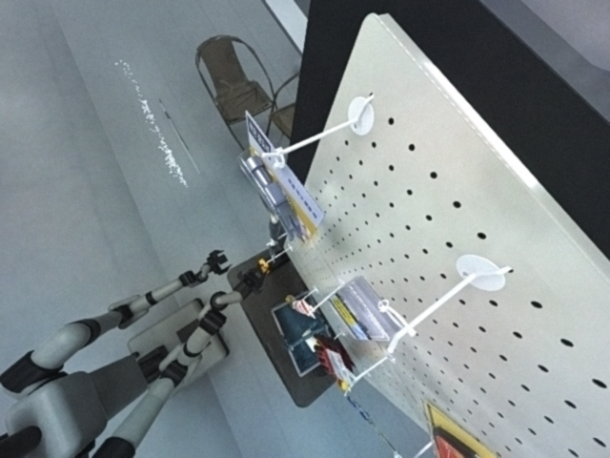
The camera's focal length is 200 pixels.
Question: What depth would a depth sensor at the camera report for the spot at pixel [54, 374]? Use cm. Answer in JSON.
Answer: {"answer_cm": 58.2}

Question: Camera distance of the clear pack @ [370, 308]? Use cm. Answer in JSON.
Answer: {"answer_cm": 18.4}

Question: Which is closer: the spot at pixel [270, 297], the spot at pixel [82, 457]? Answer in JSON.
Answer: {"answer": "spot at pixel [82, 457]"}

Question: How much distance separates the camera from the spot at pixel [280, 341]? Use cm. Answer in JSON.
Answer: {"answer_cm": 101.9}

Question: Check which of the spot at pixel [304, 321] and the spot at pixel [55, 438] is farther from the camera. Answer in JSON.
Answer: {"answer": "spot at pixel [304, 321]"}

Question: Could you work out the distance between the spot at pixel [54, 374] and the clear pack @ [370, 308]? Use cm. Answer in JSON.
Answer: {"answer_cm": 94.0}

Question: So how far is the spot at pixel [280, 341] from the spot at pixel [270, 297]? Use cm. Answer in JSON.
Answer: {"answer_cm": 21.9}

